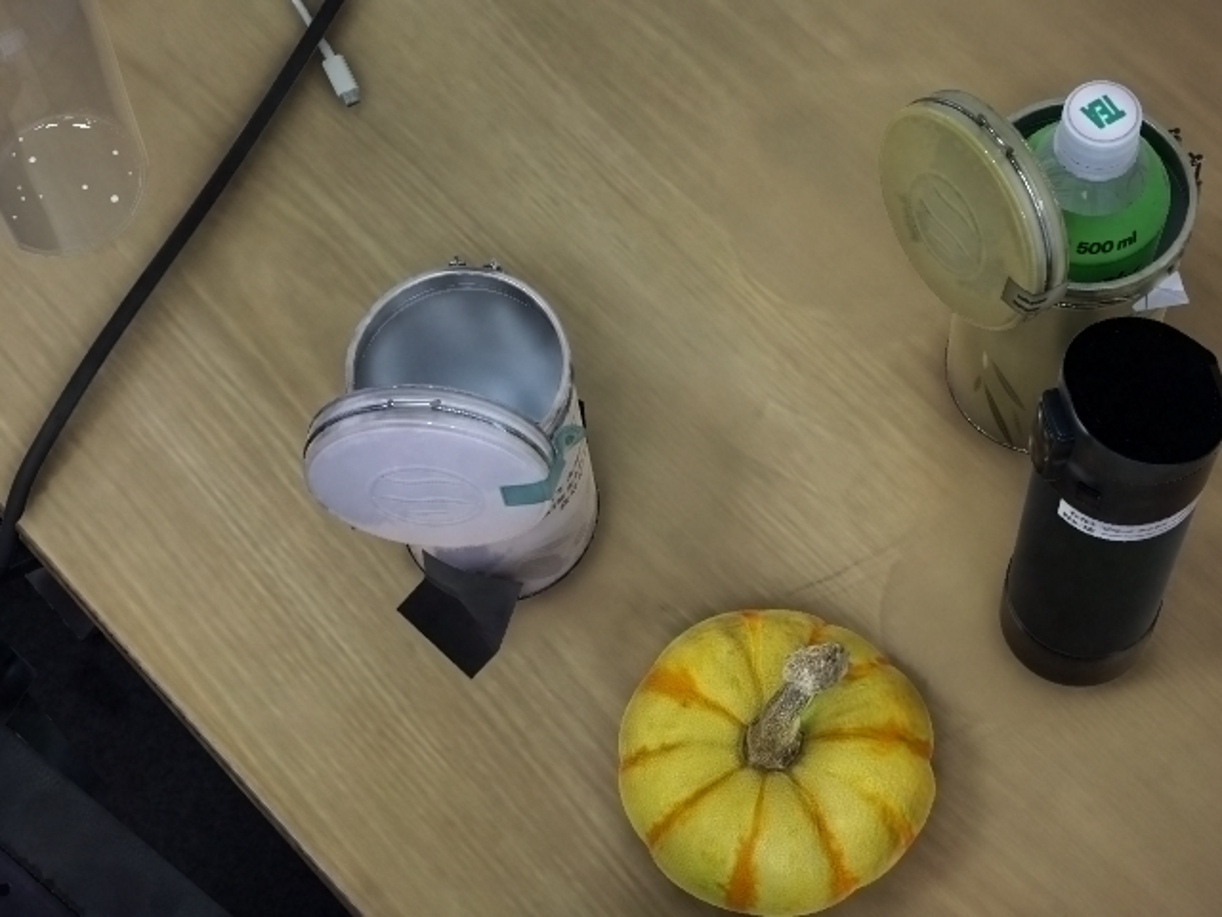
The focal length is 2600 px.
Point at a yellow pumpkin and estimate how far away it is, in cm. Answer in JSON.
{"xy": [779, 818], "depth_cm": 103.1}
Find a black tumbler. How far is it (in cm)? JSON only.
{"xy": [1108, 616], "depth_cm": 103.8}
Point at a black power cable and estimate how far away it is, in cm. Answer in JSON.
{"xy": [69, 392], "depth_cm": 119.1}
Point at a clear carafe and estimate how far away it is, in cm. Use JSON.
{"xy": [33, 161], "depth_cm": 115.6}
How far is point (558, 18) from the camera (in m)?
1.281
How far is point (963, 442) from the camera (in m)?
1.166
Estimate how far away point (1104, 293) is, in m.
1.025
